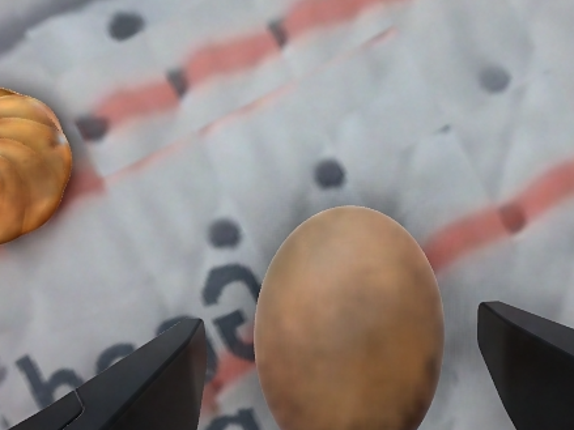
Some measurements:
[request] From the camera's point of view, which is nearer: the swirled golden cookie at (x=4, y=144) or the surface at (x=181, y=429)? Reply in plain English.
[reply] Pretty sure it's the surface at (x=181, y=429).
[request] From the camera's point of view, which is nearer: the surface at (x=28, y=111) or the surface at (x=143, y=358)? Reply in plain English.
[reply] Pretty sure it's the surface at (x=143, y=358).
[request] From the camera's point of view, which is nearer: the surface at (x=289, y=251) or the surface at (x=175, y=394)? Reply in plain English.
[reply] Pretty sure it's the surface at (x=175, y=394).
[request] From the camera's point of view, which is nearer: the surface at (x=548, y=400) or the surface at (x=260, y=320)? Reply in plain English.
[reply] Pretty sure it's the surface at (x=548, y=400).
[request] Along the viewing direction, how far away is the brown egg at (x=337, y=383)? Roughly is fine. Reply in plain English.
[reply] That's 10 cm.
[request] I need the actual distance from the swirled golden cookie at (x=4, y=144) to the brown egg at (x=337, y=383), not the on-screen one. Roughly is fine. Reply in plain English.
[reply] Looks like 10 cm.
